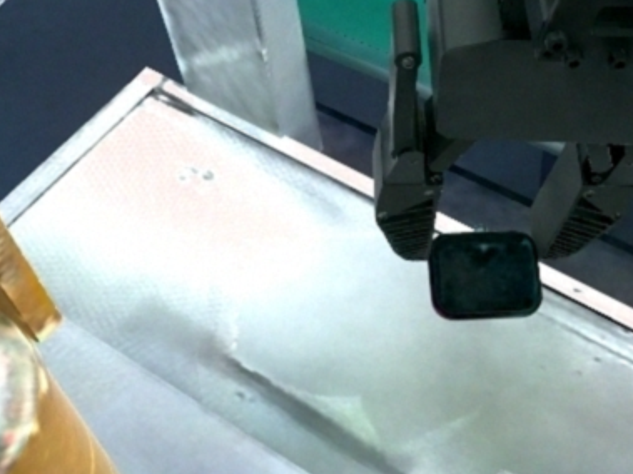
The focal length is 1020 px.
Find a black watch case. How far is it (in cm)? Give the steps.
Position in the image: (463, 284)
Edges: (429, 275), (539, 269)
Apparent size = sqrt((539 - 429)**2 + (275 - 269)**2) = 110 px
True size ~ 4.6 cm
Distance from the camera = focal length * true size / apparent size = 1020 * 4.6 / 110 = 42.7 cm
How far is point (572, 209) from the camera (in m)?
0.39
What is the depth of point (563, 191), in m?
0.40
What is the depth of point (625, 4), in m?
0.24
